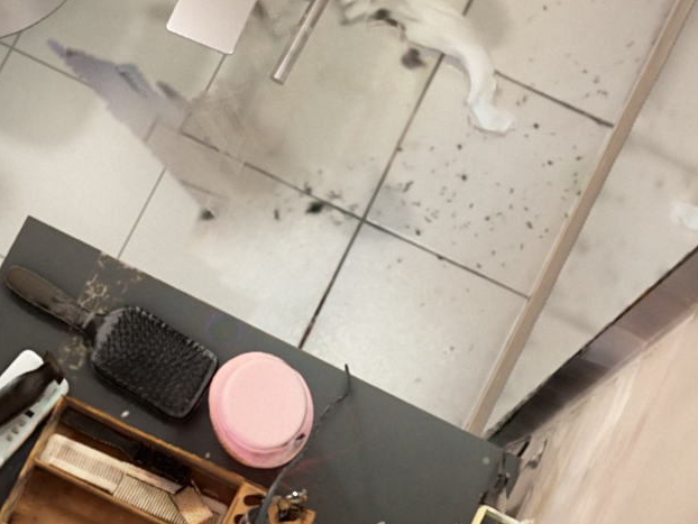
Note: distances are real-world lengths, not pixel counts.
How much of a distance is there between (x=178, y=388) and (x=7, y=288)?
0.23m

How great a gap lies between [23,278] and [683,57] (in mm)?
943

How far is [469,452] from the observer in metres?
1.92

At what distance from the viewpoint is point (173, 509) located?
187.7 cm

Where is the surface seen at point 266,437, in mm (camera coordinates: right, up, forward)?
(-85, -181, 1750)

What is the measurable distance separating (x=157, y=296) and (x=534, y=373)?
488mm

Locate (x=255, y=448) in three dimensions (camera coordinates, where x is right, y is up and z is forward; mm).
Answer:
(-97, -193, 1748)

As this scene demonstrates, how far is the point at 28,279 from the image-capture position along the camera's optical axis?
75.08 inches

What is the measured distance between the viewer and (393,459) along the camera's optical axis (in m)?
1.91

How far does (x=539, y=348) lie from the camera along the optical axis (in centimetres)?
222.2

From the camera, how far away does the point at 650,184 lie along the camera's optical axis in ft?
6.19

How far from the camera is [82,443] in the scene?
1891 mm

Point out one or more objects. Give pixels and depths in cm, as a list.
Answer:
- black paddle brush [157,355]: 189.9 cm

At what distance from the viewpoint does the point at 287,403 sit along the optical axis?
1761mm
